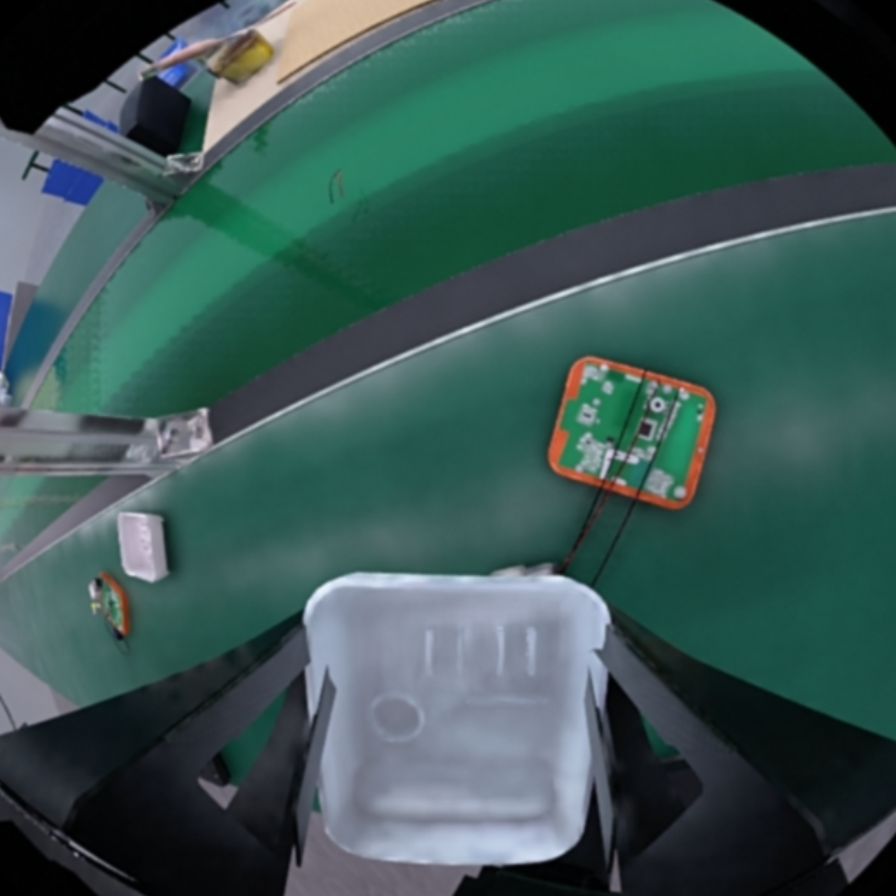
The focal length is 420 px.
(1) how much distance between gripper fingers and the metal frame pillar at pixel column 95, row 446
Answer in cm.
Solution: That's about 31.4cm.
(2) Determine the left-right offset of the green circuit board at pixel column 679, row 439 from the fingertips. Answer in cm.
Solution: About 10.8cm right.
(3) How much does the wrist need to advance for the fingertips to be even with the green circuit board at pixel column 679, row 439, in cm?
Solution: Roughly 10.6cm.
